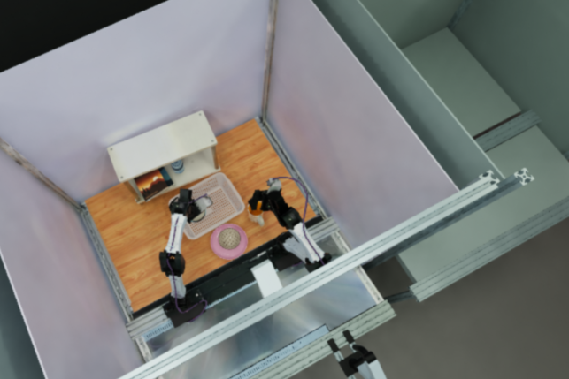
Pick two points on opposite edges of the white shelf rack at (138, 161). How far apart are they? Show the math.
Real size ≈ 50.1 cm
Opposite edges: (118, 178), (216, 139)
Size in the image = sqrt((216 - 118)^2 + (178 - 139)^2) = 105 px
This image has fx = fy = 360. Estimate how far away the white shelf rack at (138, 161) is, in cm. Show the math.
Distance = focal length * real size / size in the image = 360 * 50.1 / 105 = 171.8 cm
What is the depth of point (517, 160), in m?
2.04
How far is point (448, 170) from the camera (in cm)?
122.0
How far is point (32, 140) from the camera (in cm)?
150.0
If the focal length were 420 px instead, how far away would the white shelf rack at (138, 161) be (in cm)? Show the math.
Distance = focal length * real size / size in the image = 420 * 50.1 / 105 = 200.4 cm
